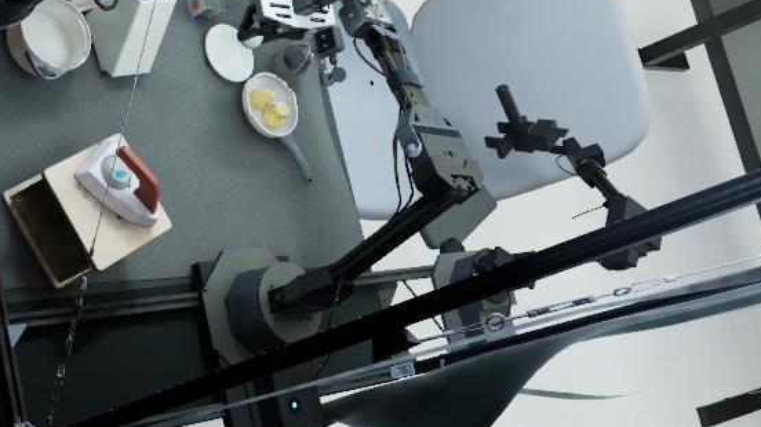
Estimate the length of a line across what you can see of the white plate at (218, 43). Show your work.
Actual size ≈ 10.3 cm
Edge pixels: (211, 28), (246, 79)
Size in pixels = √((246 - 211)² + (79 - 28)²) = 62 px
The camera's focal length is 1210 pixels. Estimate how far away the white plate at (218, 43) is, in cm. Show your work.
Depth = focal length × actual size / size in pixels = 1210 × 10.3 / 62 = 201.0 cm
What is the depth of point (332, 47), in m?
2.13
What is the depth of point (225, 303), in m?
1.80
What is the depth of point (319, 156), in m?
2.08
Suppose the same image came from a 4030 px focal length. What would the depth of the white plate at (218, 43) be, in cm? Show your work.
Depth = focal length × actual size / size in pixels = 4030 × 10.3 / 62 = 669.5 cm
